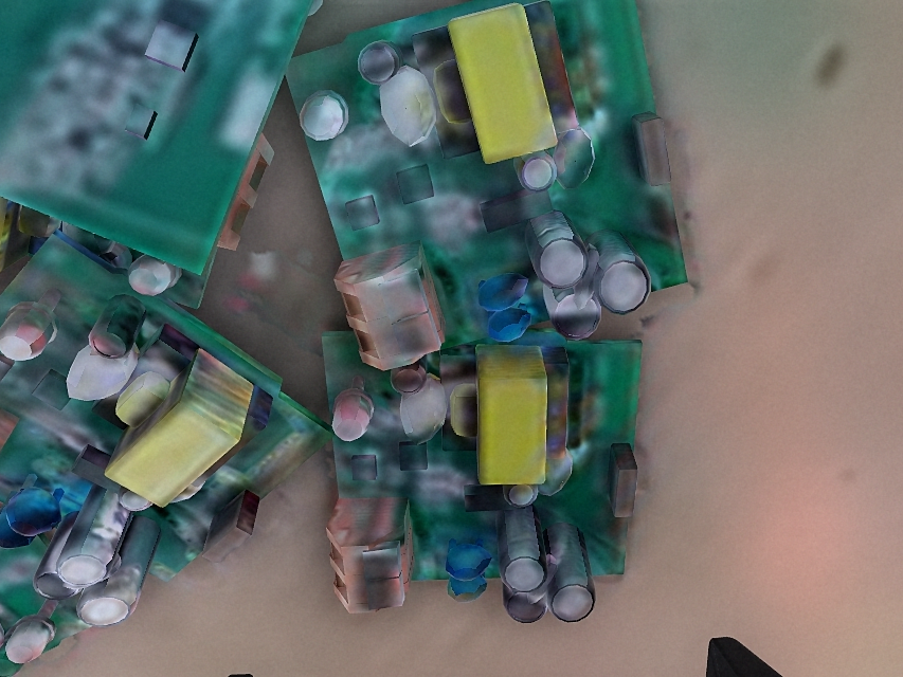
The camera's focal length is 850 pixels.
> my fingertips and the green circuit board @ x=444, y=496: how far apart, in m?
0.037
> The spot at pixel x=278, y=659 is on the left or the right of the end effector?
left
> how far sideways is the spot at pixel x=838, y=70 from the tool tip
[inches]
right by 2.0
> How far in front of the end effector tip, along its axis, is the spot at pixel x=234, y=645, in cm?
3.9
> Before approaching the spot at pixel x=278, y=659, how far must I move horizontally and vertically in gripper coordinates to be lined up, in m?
left by 0.037, then down by 0.029
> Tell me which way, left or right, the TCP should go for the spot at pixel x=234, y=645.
left
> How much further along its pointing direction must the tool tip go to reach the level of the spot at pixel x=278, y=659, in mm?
39
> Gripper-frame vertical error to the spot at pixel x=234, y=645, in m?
down by 0.025
